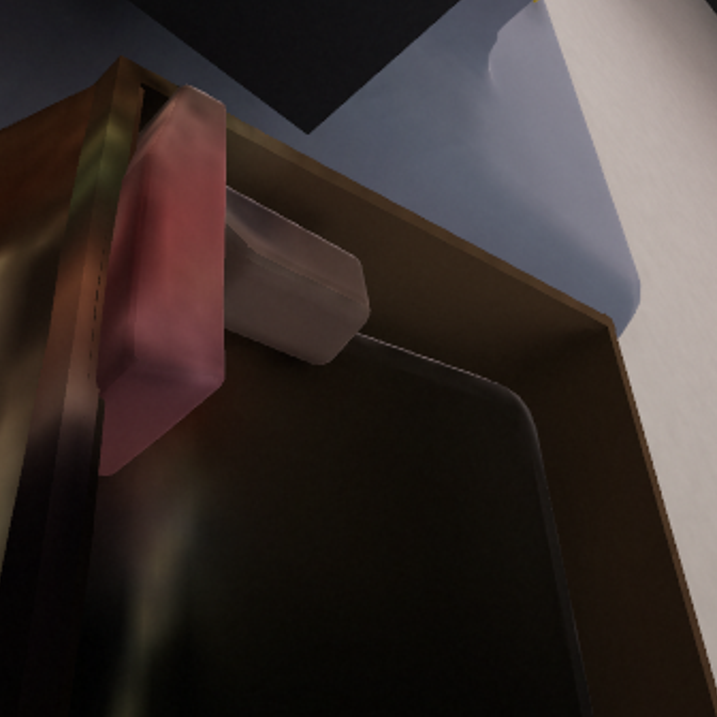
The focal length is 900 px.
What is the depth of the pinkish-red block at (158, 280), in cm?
13.8
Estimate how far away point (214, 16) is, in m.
0.396
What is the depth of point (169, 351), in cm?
13.6
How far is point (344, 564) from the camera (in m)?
0.193
